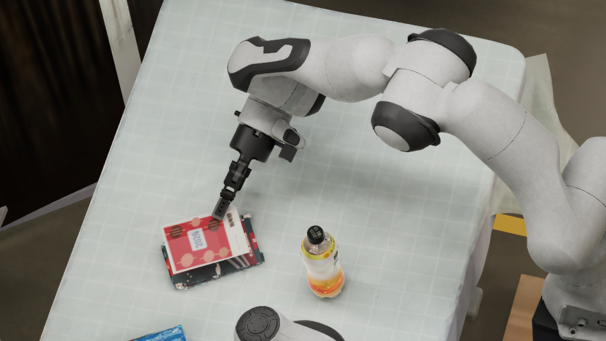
The z-distance from the camera to the orange drink bottle at pixel column 319, row 276 is 4.35 m.
The scene depth at the spot at pixel column 328, row 243 is 4.28 m.
The spot at pixel column 196, row 251 lies at roughly 4.43 m from the camera.
Straight-line distance, the orange drink bottle at pixel column 319, row 276 to the spot at pixel column 298, row 289: 0.11 m.
Seen from the camera, the spot at pixel column 83, row 179 lies at a depth of 5.35 m.
The scene depth at the spot at pixel column 183, row 237 is 4.44 m.
Measured from the camera, the spot at pixel column 298, row 289 is 4.44 m away.
